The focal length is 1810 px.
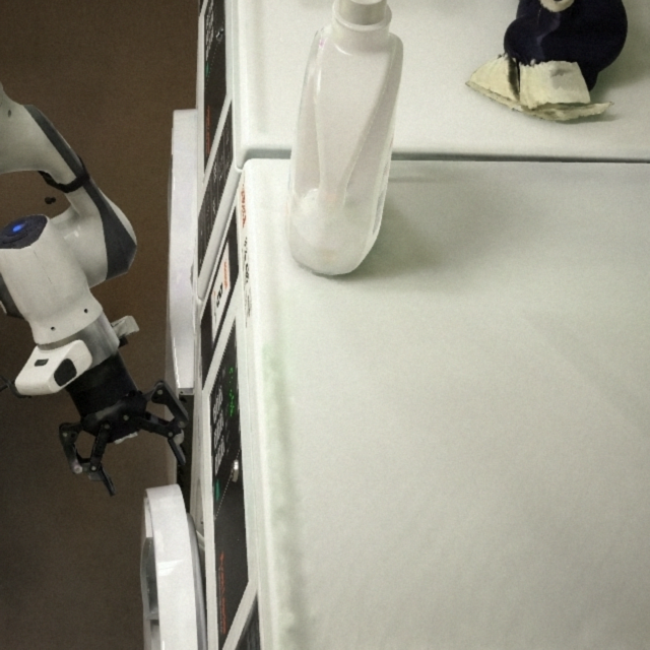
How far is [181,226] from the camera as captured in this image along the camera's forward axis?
2.40 metres

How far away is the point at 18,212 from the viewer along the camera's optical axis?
352.8 cm

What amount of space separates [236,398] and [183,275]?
0.55 meters

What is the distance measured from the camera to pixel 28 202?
3.55 metres

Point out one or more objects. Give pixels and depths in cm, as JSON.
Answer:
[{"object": "dark navy cloth", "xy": [581, 46], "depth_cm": 207.9}, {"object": "laundry detergent bottle", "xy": [356, 62], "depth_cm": 174.1}]

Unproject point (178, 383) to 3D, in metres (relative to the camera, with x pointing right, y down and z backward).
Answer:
(-0.189, 0.075, -2.322)

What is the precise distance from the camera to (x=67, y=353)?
6.750 ft

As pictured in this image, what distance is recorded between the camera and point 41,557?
2.97 metres

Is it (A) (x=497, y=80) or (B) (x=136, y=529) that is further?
(B) (x=136, y=529)

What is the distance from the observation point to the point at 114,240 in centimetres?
214.0

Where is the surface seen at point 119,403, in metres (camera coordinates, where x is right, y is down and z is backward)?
(-0.243, 0.093, -2.130)

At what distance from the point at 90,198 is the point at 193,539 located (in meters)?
0.41

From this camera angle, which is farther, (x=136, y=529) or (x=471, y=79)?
(x=136, y=529)

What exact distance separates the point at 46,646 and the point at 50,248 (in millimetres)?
1016

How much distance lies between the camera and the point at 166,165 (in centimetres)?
365.5

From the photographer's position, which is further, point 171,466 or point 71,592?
point 71,592

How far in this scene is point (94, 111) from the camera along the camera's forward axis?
12.314 feet

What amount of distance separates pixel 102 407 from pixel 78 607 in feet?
2.93
